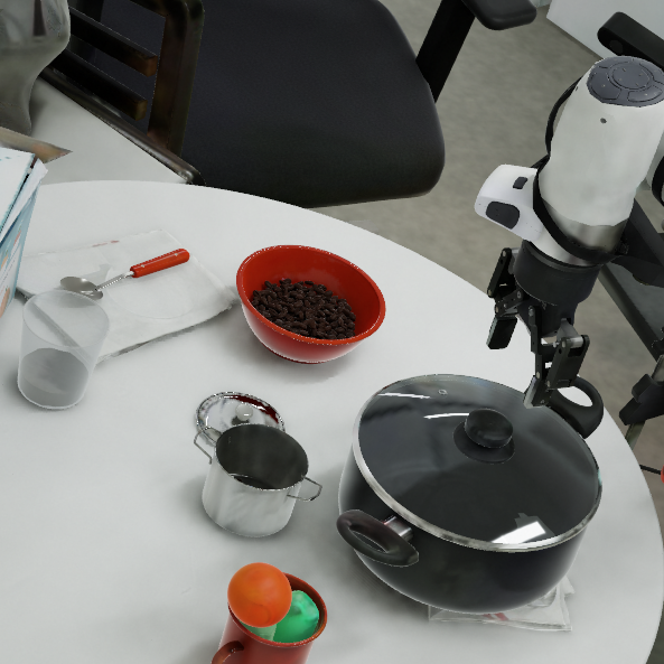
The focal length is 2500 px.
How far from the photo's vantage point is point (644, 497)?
102.51 inches

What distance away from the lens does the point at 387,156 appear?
136.25 inches

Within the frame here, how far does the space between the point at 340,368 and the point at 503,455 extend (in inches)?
12.60

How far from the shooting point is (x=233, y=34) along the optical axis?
3.589 m

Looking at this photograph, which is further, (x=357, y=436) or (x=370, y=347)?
(x=370, y=347)

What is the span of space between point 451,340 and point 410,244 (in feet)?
4.631

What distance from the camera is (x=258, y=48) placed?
11.734 ft

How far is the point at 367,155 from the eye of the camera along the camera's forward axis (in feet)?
11.310

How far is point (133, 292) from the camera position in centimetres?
264.1

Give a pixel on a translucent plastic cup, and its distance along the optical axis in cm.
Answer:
[48,362], 244.0 cm

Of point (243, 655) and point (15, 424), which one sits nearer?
point (243, 655)

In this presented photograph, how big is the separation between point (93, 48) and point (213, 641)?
1.331 meters

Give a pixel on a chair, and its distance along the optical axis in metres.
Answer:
(168, 100), 3.099 metres

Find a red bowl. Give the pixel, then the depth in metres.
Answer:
(261, 264), 2.675 metres

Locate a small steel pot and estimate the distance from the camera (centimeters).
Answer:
[256, 455], 246.5 centimeters

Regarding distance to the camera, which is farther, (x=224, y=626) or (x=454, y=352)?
(x=454, y=352)

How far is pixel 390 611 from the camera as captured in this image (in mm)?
2384

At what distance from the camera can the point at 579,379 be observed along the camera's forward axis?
99.68 inches

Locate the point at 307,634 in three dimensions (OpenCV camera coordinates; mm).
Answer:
(-22, 272, 2251)

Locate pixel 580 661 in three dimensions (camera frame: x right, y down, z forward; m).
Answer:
(0.238, 0.316, 2.395)

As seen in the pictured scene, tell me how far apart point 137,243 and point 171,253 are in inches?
1.66
